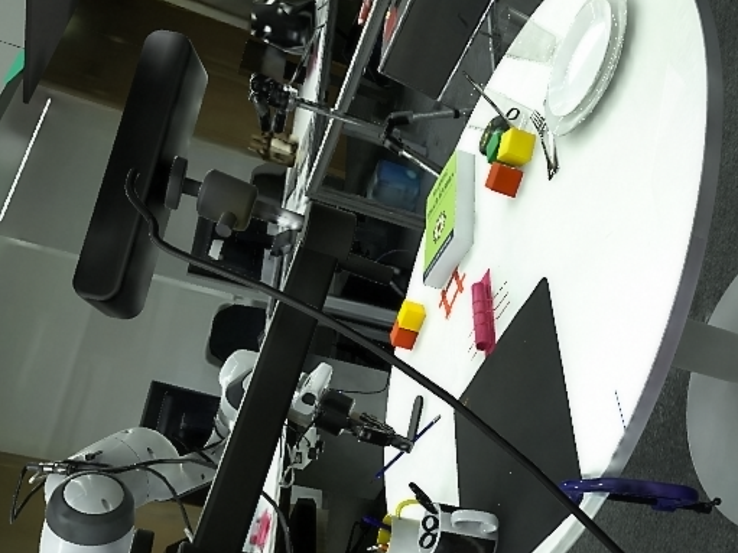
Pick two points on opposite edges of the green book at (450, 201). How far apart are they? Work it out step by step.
Physical span ≈ 29.0 cm
Edge pixels: (447, 279), (453, 151)
Span in the image = √((453 - 447)² + (279 - 151)²) = 128 px
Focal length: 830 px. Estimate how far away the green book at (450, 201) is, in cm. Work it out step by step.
Distance = focal length · physical span / span in the image = 830 · 29.0 / 128 = 188.0 cm
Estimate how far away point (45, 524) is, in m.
1.018
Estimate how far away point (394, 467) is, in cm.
188.5
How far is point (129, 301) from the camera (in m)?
0.482
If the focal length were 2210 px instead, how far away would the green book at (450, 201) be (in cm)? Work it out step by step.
Distance = focal length · physical span / span in the image = 2210 · 29.0 / 128 = 500.7 cm
